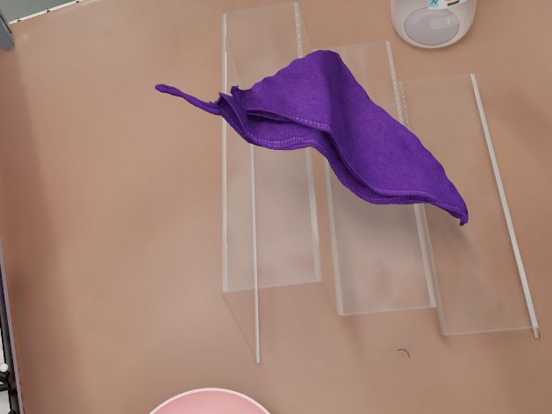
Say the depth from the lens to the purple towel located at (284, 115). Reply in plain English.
The distance from the camera to the purple towel located at (284, 115) is 0.56 metres.

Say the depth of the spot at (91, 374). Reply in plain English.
The distance from the camera to the spot at (91, 374) is 0.64 metres.

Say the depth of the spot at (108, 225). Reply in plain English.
The distance from the camera to the spot at (108, 225) is 0.73 metres.

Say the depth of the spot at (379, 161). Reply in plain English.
The distance from the camera to the spot at (379, 161) is 0.60 metres.

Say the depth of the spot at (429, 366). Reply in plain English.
The distance from the camera to the spot at (429, 366) is 0.60 metres.

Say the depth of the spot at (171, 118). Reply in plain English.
The distance from the camera to the spot at (171, 118) is 0.79 metres.

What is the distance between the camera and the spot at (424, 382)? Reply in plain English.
The camera is separated from the spot at (424, 382) by 0.59 metres.

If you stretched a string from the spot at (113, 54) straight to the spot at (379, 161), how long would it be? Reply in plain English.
The spot at (379, 161) lies at a distance from the spot at (113, 54) of about 0.41 metres.

